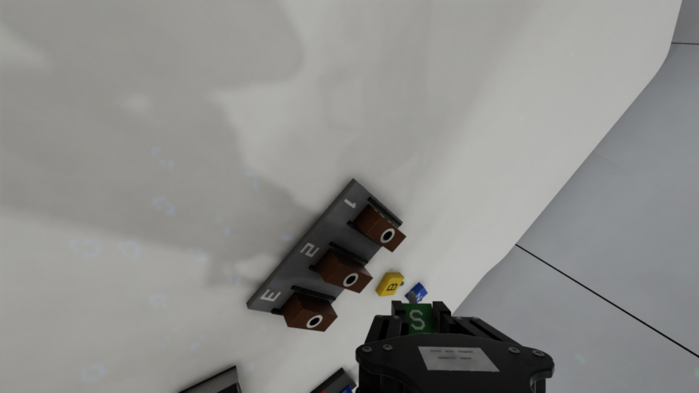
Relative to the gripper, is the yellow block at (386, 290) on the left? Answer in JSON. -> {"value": true}
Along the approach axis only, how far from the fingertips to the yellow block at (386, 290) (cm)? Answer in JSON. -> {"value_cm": 8.8}
